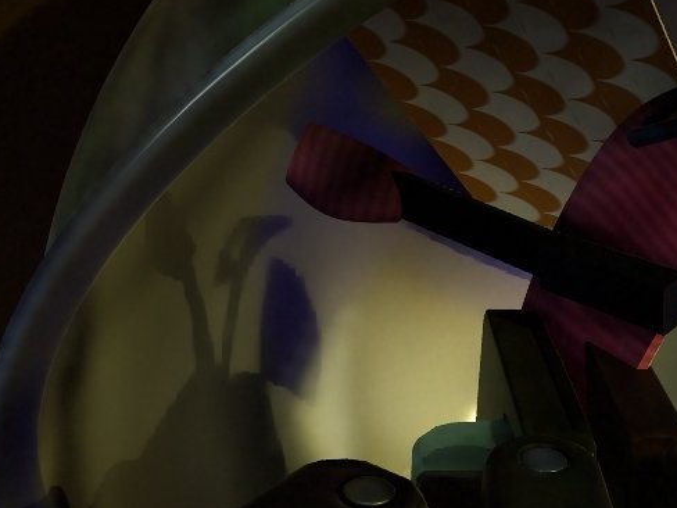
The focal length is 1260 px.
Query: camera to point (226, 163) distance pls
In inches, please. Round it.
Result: 8 inches from the camera.
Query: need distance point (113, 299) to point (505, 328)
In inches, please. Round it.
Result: It comes to 3 inches.
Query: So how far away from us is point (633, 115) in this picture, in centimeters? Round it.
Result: About 16 centimeters from the camera.
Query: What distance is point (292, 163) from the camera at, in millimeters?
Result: The camera is 169 millimeters from point (292, 163).
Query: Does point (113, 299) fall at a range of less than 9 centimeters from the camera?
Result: nope
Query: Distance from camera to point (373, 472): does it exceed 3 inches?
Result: yep
